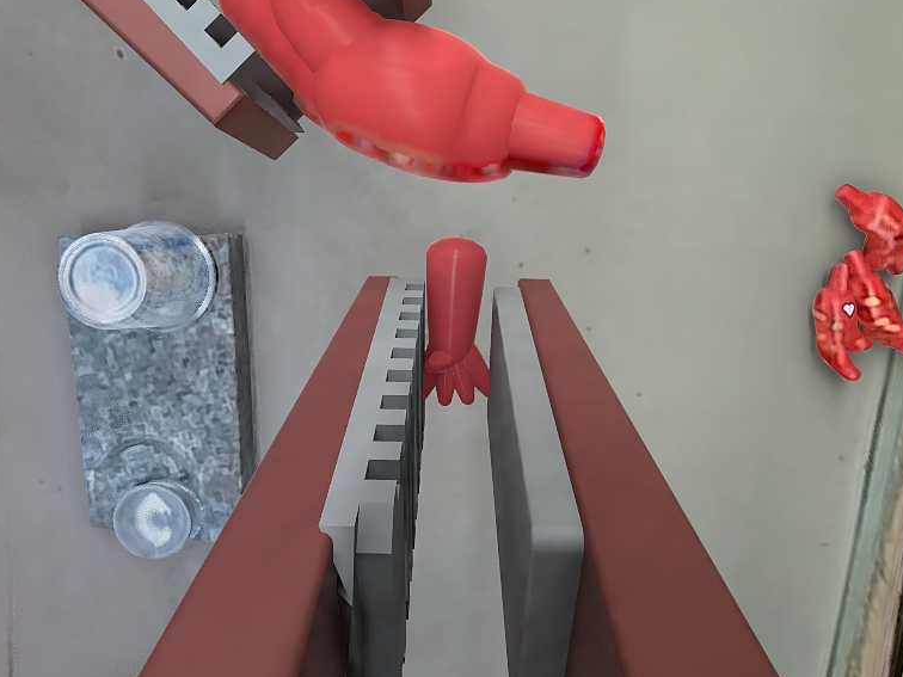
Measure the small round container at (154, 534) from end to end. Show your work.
Physical size ~ 2.8 cm
Edge pixels: (113, 520), (194, 520)
Size in pixels = 194 - 113 = 81 px
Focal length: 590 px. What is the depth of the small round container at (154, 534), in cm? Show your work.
Depth = focal length * physical size / size in pixels = 590 * 2.8 / 81 = 20.4 cm
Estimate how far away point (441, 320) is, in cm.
7.0
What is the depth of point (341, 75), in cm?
5.8
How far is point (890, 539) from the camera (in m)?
0.228
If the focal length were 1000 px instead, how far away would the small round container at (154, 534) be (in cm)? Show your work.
Depth = focal length * physical size / size in pixels = 1000 * 2.8 / 81 = 34.6 cm
